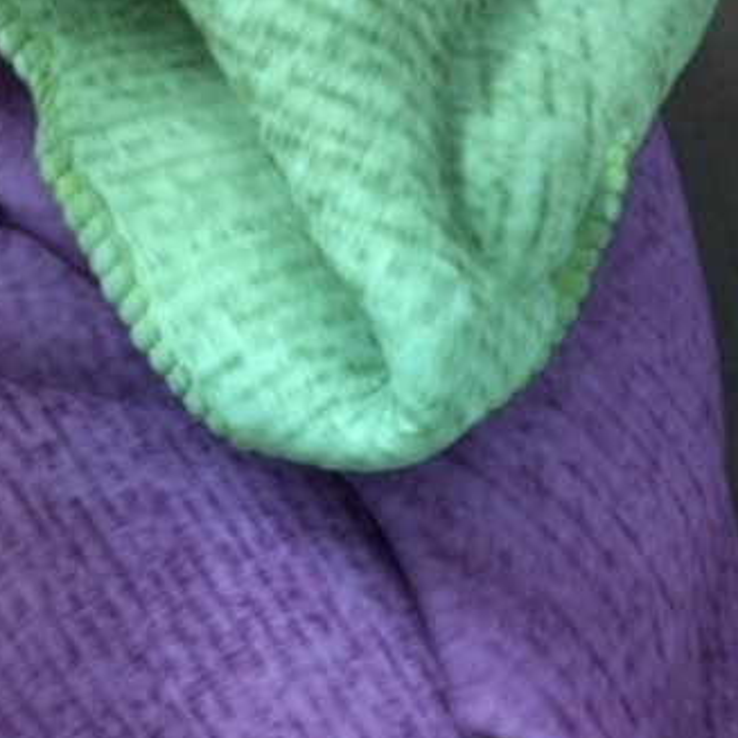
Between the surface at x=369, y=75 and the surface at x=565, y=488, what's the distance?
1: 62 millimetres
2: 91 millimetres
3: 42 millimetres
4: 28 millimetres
1

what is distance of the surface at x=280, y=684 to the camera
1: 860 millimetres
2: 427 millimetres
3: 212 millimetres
2

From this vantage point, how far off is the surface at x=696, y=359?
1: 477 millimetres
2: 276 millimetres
1

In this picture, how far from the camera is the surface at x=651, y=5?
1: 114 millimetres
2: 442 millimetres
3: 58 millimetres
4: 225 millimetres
2

